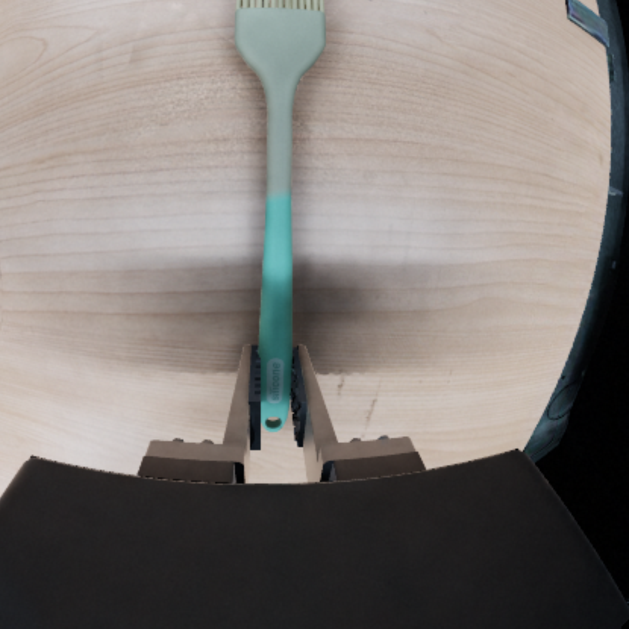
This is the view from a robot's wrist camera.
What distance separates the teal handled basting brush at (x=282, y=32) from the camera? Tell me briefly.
3.3 inches, roughly.

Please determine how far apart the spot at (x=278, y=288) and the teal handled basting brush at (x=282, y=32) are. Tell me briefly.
Straight line: 3.6 inches.

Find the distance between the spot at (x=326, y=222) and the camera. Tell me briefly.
Depth: 5.2 inches.

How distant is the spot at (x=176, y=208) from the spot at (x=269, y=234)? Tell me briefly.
It's about 1.7 inches.

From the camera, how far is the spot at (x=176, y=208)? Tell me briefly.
4.8 inches, roughly.

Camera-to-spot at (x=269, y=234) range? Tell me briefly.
4.5 inches.

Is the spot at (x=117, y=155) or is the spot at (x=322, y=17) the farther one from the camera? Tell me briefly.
The more distant is the spot at (x=117, y=155).

